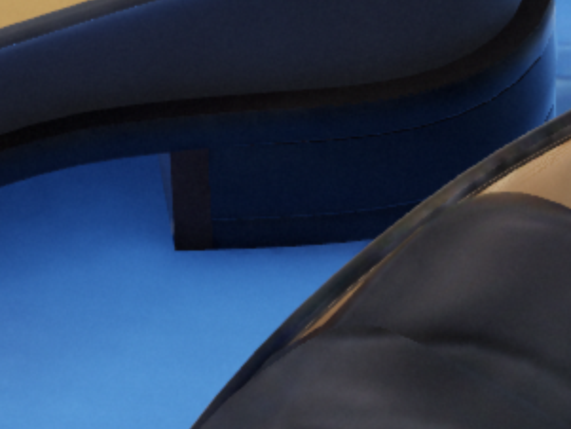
| est. distance the surface at <18, 169> to the surface at <200, 194> | 3 centimetres. |
| the surface at <287, 234> camera depth | 66 centimetres. |
| lens-to-surface at <133, 131> distance | 65 centimetres. |
